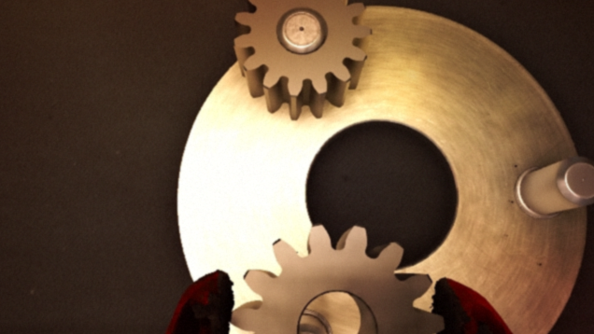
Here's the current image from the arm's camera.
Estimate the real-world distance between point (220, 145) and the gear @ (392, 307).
9.3 cm
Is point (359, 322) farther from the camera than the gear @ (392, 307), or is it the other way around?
point (359, 322)
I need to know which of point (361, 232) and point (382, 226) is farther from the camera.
point (382, 226)
